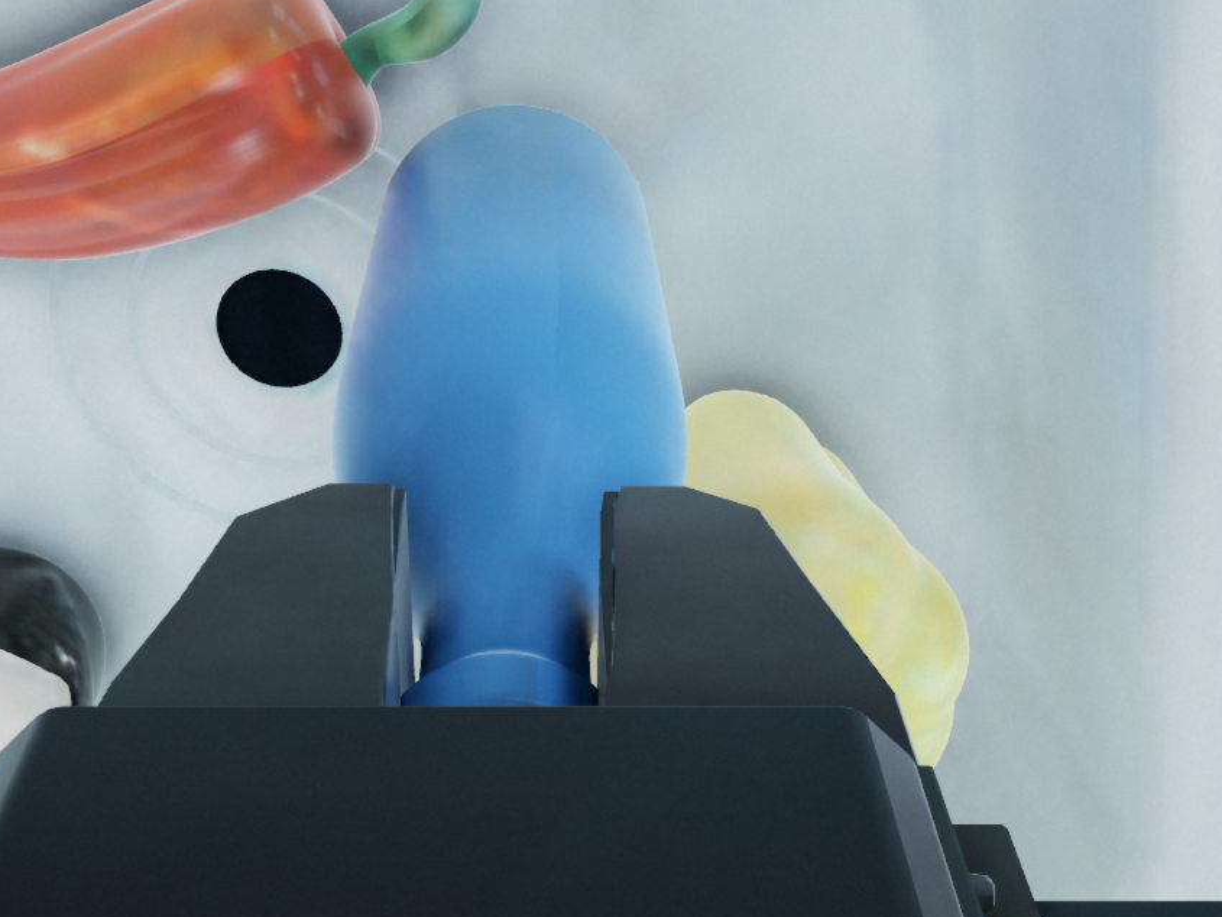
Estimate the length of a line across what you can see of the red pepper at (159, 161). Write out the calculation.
Physical size ≈ 2.6 cm
Edges: (118, 17), (182, 240)
Size in pixels = sqrt((182 - 118)^2 + (240 - 17)^2) = 232 px
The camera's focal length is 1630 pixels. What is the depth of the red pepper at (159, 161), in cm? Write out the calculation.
Distance = focal length * physical size / size in pixels = 1630 * 2.6 / 232 = 18.3 cm
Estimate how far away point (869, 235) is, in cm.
21.8
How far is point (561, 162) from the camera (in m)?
0.17
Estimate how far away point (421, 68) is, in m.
0.21
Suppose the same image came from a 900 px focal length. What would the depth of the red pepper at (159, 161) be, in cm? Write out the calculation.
Distance = focal length * physical size / size in pixels = 900 * 2.6 / 232 = 10.1 cm
